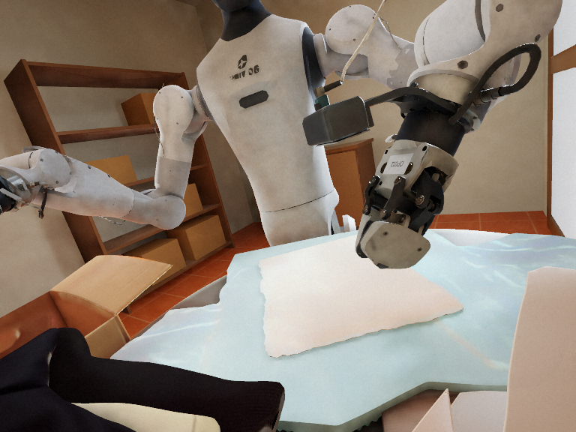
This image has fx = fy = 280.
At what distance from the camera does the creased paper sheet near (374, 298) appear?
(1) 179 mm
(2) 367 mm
(2) 367 mm
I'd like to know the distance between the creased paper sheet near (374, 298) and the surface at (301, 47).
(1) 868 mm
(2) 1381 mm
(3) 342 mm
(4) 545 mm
(4) 545 mm
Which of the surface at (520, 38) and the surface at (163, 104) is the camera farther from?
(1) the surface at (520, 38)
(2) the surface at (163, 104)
(2) the surface at (163, 104)
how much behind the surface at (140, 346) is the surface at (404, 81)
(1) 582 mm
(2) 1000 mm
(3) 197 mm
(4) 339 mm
(3) 197 mm
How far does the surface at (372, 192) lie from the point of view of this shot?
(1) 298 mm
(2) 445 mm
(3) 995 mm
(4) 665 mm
(1) 298 mm
